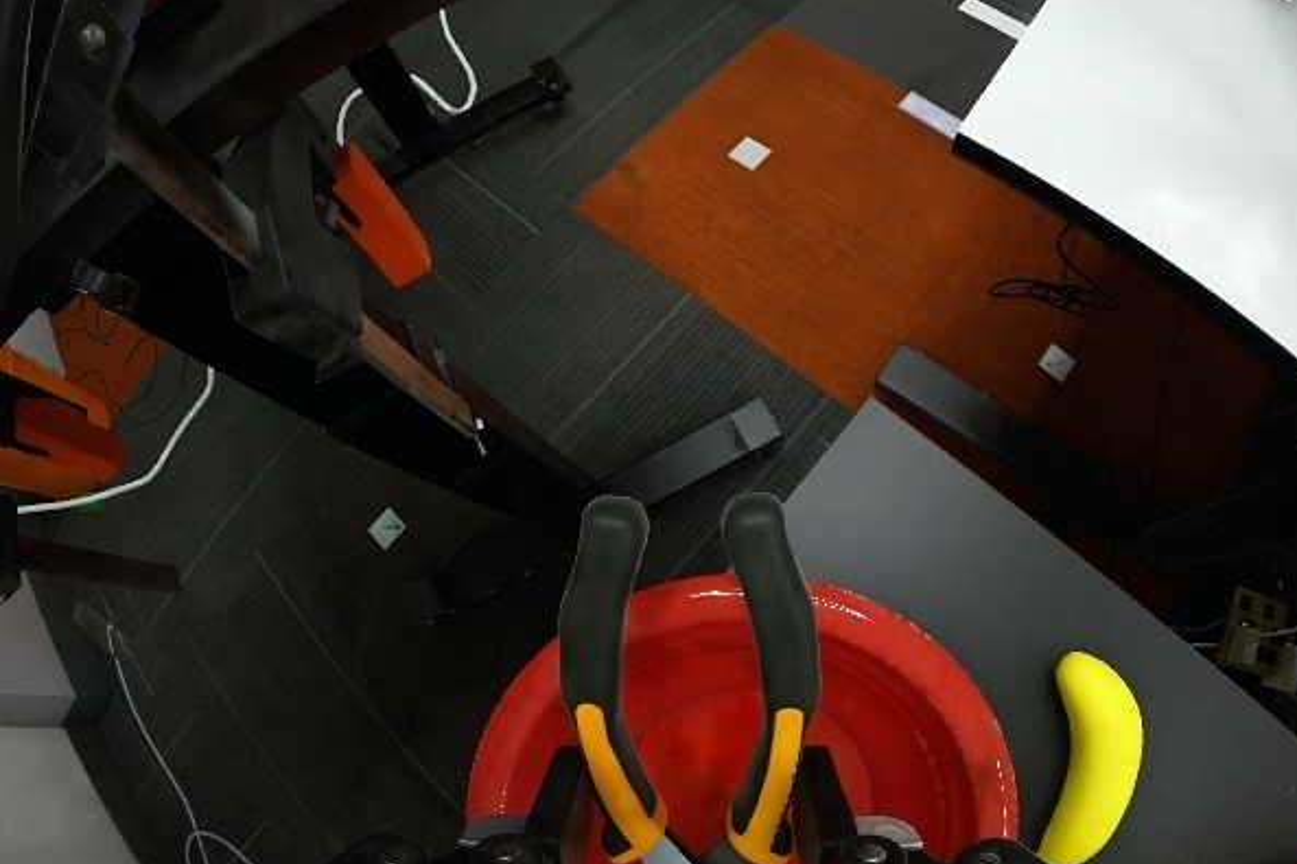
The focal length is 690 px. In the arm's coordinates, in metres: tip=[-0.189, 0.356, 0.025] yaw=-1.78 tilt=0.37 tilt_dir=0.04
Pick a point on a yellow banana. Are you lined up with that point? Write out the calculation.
Yellow banana: pixel (1096, 690)
Going straight down, the gripper lands at: (722, 717)
Offset right in the image ≈ 0.136 m
Offset up in the image ≈ 0.001 m
Image right, in the arm's axes = (cos(yaw), sin(yaw)) = (cos(-1.78), sin(-1.78)) = (-0.208, -0.978)
Image up, in the arm's axes = (-sin(yaw), cos(yaw)) = (0.978, -0.208)
Move = offset right × image right + offset up × image up = 0.136 × (-0.208, -0.978) + 0.001 × (0.978, -0.208) = (-0.027, -0.133) m
New position = tip + move = (-0.189, 0.356) + (-0.027, -0.133) = (-0.216, 0.223) m
Distance to move = √((-0.027)² + (-0.133)²) = 0.136 m
Lined up (within 0.02 m)? 0.136 ≥ 0.02, so no
